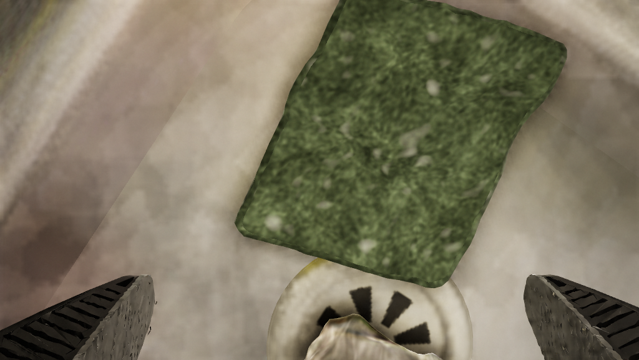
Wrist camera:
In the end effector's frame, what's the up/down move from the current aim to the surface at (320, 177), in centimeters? Up 0.5 cm.
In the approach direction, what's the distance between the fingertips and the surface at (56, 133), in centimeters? 5.3 cm.
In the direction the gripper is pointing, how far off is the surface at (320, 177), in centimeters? 3.3 cm.
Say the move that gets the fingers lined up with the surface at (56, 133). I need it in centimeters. Left 9.8 cm, up 1.3 cm.
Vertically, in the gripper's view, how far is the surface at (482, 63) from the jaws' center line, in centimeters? Up 3.8 cm.
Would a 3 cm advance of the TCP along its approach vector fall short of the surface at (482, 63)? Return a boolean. True
